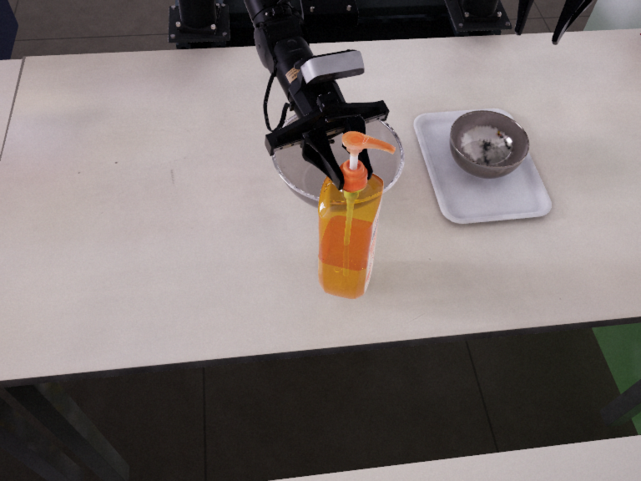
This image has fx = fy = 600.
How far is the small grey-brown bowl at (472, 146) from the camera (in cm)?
102.8
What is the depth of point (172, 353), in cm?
85.6
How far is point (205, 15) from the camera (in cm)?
118.9
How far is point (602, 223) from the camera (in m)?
1.023
